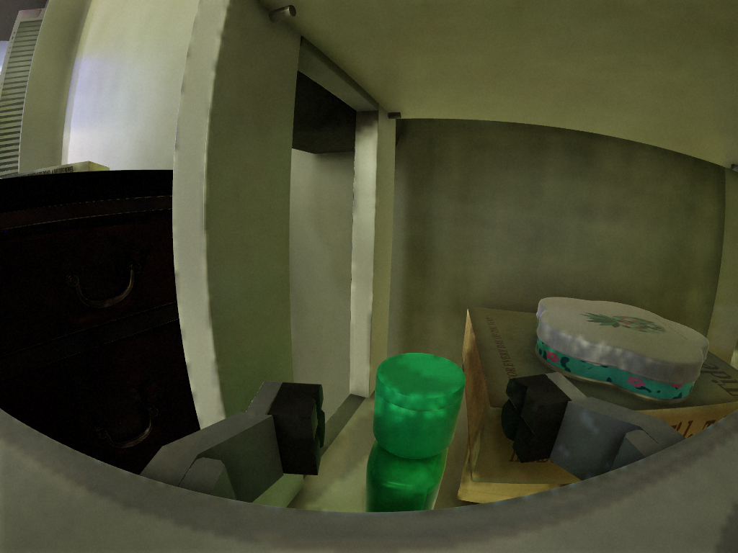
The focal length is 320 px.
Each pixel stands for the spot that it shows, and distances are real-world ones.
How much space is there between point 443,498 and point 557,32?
8.47 inches

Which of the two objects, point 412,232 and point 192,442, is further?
point 412,232

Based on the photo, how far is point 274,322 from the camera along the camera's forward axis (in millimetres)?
117

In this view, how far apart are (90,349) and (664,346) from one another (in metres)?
0.401

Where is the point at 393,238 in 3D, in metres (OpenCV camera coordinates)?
(0.023, -0.036, 0.310)

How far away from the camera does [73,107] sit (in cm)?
81.2

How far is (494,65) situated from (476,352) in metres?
0.144

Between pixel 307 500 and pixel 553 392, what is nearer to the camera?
pixel 553 392

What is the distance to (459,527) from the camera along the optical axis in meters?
0.026

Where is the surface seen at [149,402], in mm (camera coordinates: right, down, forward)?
(-226, 129, 264)

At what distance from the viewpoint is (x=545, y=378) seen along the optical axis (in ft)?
0.240

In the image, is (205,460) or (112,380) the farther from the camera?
(112,380)

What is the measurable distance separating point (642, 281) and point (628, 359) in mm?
167

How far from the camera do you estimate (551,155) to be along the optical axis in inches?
9.02

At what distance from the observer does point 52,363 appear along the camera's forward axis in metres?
0.172

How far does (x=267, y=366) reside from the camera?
4.48 inches

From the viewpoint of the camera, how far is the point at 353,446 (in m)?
0.181
